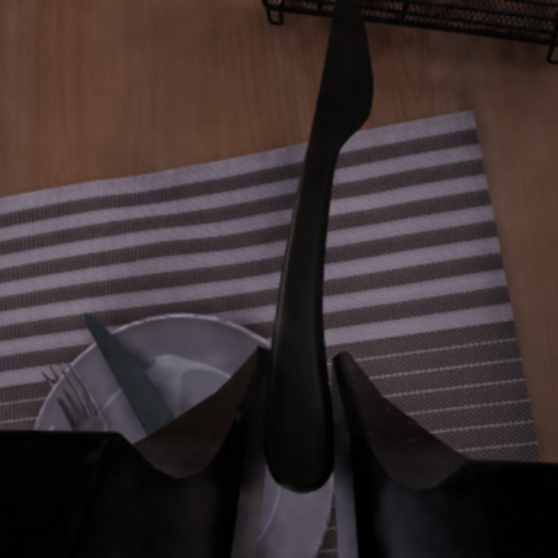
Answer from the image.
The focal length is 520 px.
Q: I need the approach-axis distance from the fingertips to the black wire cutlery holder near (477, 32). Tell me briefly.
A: Looks like 25.8 cm.
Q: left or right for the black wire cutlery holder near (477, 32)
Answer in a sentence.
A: That's right.
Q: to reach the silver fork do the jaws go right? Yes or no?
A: no
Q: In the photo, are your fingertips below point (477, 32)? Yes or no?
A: Yes.
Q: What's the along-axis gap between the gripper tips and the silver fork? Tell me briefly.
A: 7.4 cm more.
